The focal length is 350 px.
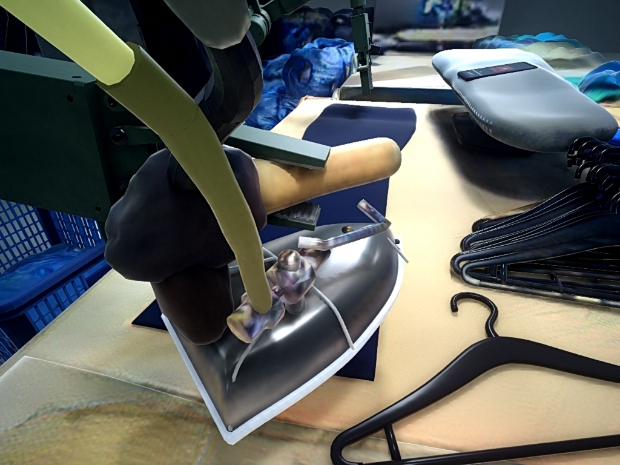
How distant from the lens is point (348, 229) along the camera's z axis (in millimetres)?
284

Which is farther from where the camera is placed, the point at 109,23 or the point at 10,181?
the point at 109,23

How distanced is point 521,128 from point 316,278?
47.8 cm

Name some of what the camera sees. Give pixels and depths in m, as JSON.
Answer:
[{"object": "blue basket", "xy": [10, 327], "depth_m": 0.976}, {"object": "steam iron", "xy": [199, 287], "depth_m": 0.185}, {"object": "grey sleeve ironing board", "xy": [494, 108], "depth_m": 0.625}, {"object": "black plastic hanger", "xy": [447, 383], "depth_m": 0.316}]

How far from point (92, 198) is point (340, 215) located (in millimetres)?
400

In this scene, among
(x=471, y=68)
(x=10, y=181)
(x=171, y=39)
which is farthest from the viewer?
(x=471, y=68)

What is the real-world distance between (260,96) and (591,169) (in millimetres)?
537

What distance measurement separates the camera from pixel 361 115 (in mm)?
1110

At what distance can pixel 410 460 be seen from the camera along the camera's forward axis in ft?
0.861

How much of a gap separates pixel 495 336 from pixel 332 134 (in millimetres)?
719

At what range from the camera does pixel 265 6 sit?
3.308ft

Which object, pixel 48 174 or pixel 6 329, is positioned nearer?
pixel 48 174

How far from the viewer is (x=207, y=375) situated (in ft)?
0.745

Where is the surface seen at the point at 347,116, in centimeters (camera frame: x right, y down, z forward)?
(11.7, -36.5, 110.6)

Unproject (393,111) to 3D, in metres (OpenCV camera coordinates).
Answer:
(0.267, -0.387, 1.125)

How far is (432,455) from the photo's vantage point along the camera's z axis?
0.267 meters

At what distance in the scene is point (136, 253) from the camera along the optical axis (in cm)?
16.5

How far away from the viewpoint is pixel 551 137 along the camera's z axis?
0.529 m
